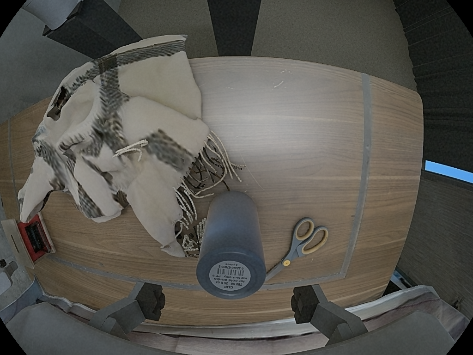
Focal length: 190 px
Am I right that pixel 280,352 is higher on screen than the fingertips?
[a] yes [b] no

b

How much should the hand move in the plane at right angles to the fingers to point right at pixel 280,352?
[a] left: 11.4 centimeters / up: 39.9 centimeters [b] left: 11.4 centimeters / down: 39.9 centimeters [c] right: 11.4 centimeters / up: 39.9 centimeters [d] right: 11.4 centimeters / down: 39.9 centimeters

d

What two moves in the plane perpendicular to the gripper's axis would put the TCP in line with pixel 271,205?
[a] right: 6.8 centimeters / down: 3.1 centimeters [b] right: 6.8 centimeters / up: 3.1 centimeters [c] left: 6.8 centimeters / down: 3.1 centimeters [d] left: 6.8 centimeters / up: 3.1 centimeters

a

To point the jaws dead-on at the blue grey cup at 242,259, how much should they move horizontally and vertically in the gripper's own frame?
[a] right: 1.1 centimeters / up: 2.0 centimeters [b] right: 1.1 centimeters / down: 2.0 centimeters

b

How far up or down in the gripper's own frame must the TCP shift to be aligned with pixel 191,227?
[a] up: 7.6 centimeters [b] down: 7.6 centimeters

b

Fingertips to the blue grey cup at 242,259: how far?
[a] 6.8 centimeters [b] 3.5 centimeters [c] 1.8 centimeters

a

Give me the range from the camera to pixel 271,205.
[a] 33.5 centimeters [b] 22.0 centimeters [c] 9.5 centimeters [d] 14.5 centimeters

a

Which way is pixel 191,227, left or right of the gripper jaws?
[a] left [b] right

a

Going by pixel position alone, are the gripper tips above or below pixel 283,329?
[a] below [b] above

b

